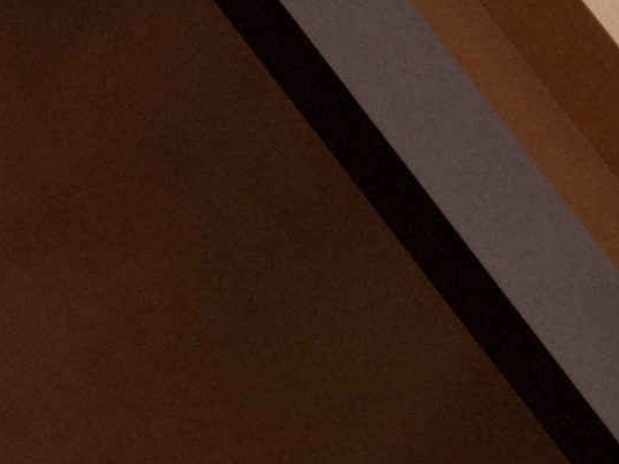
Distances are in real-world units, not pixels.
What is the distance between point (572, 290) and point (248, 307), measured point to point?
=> 83 centimetres.
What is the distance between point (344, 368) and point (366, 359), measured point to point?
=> 3 centimetres.
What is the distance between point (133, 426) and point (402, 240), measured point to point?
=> 72 centimetres.
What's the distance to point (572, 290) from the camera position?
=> 22 centimetres.
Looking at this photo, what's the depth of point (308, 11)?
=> 25 centimetres.
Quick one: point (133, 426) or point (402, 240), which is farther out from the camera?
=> Point (133, 426).
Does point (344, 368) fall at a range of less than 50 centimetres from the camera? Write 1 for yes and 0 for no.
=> 0
